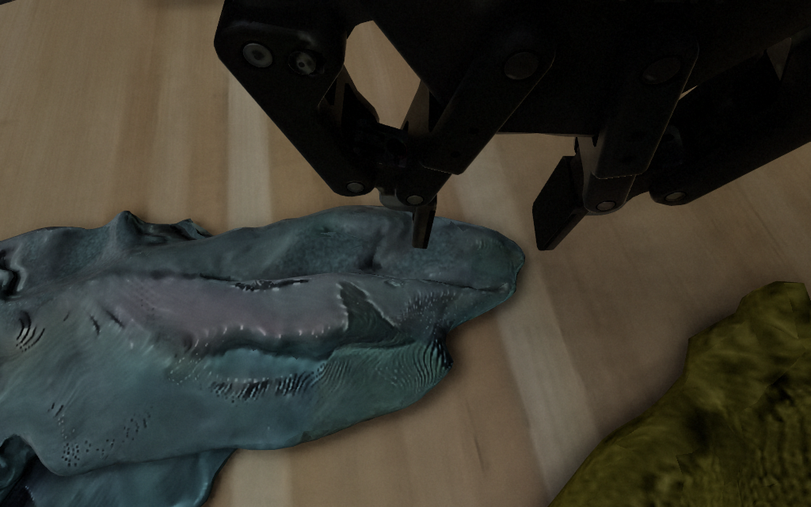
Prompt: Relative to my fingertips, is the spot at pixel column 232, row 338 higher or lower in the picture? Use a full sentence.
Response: The spot at pixel column 232, row 338 is lower in the picture.

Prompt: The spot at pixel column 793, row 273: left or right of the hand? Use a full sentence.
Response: For alignment with the spot at pixel column 793, row 273, the direction of travel is right.

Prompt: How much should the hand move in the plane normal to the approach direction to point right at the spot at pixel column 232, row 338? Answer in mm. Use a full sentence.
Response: In gripper coordinates, pointing the fingers straight at the spot at pixel column 232, row 338 calls for a shift of 112mm to the left and 40mm down.

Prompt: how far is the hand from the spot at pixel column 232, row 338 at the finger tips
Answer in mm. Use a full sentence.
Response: The gap from the gripper tips to the spot at pixel column 232, row 338 is around 124mm.

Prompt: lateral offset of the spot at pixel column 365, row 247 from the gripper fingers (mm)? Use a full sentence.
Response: The left/right displacement of the spot at pixel column 365, row 247 relative to the tool tip is 52mm to the left.

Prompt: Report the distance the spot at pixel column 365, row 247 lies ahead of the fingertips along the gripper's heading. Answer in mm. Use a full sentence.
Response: The approach depth from the fingertips to the spot at pixel column 365, row 247 is about 33mm.

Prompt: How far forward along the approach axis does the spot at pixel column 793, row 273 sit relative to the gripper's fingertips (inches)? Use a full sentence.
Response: The forward offset of the spot at pixel column 793, row 273 from the gripper's fingertips along the gripper's pointing direction is 0.3in.

